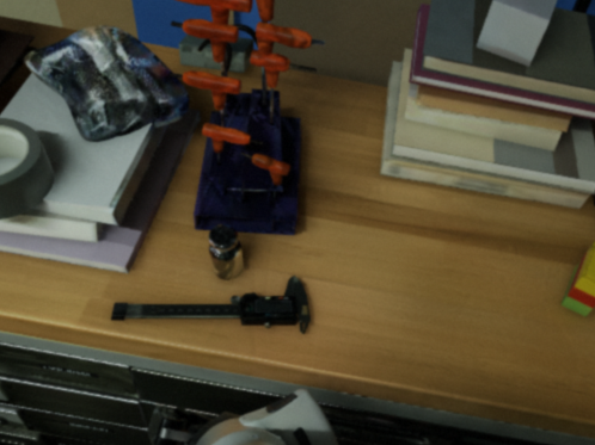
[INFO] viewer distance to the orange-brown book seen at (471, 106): 76.8 cm.
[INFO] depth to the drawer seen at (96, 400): 78.2 cm.
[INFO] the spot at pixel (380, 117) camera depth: 90.5 cm.
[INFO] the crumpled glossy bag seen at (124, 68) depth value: 72.6 cm.
